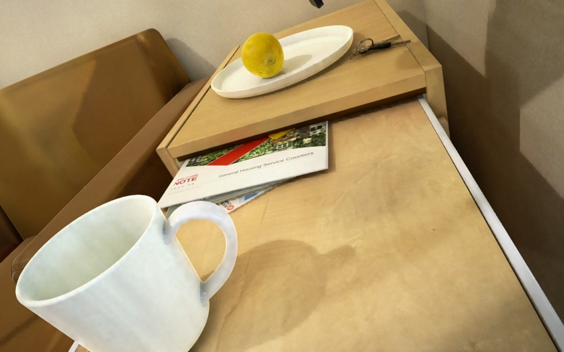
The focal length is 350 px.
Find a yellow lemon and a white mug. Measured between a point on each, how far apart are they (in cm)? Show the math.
Yellow lemon: pixel (256, 55), depth ≈ 54.5 cm
White mug: pixel (151, 305), depth ≈ 20.9 cm
Offset in the image plane ≈ 26.7 cm
Depth offset = 54.5 - 20.9 = 33.6 cm
Distance = √(offset in the image plane² + depth offset²) = √(26.7² + 33.6²) = 42.9 cm
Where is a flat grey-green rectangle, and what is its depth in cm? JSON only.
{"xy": [236, 194], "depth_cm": 39.0}
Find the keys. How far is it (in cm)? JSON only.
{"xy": [356, 51], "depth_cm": 51.7}
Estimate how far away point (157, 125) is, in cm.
74.4
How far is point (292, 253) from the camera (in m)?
0.294
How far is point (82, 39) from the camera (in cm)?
102.9
